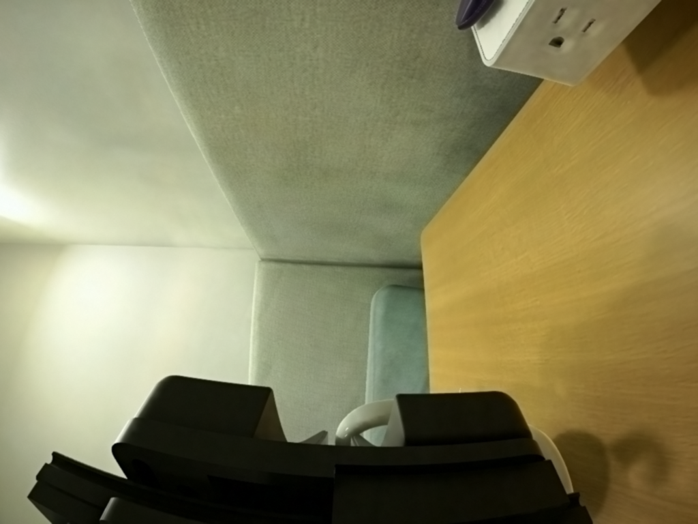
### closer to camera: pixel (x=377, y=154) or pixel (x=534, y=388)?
pixel (x=534, y=388)

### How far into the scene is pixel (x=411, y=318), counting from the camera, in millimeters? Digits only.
937

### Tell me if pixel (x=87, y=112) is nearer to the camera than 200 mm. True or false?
False.

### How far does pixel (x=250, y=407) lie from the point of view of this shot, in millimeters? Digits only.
46

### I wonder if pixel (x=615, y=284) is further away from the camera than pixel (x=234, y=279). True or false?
False.

